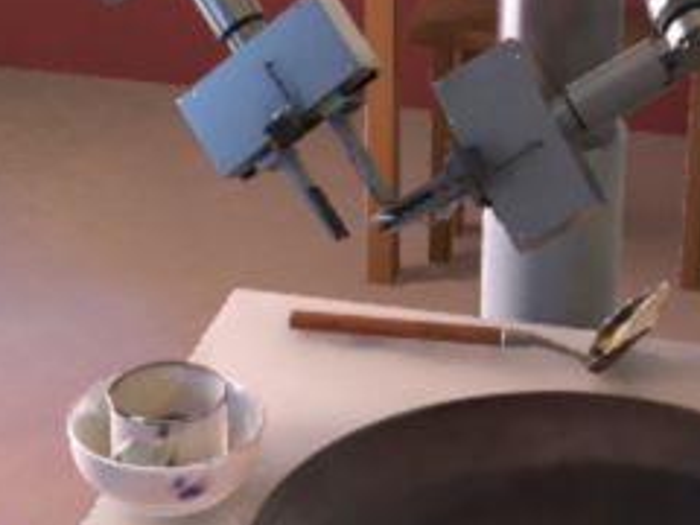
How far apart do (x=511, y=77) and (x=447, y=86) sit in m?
0.059

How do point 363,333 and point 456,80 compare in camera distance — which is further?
point 363,333

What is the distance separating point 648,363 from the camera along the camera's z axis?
255.5 centimetres

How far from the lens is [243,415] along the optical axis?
2369mm

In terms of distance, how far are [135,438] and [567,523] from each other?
1.466 feet

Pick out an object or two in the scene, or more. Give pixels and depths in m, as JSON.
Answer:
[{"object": "large black wok", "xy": [698, 497], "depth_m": 2.420}]

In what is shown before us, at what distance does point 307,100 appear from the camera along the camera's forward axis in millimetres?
2179

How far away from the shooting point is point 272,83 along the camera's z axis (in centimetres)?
219.3

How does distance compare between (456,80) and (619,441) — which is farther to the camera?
(619,441)

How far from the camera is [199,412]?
236.5 cm

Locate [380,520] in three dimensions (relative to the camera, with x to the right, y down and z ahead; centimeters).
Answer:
(2.9, 24.5, 240.2)

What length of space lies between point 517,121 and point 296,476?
422 millimetres

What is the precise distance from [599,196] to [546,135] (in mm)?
69

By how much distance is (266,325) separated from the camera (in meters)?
2.628

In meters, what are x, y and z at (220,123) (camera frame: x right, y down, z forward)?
(-0.113, -0.121, 2.218)

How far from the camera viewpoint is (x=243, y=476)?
2.292 meters

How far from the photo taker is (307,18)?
2176mm
